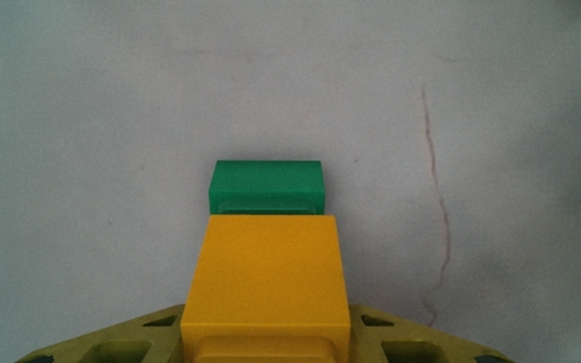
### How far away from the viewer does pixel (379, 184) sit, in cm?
15.3 cm

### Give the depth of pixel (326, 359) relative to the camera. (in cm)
8.7 cm

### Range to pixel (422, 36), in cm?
13.1 cm

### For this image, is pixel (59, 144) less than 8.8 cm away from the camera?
No

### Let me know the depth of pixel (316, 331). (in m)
0.090 m

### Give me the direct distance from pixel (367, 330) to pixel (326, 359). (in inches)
0.4 in

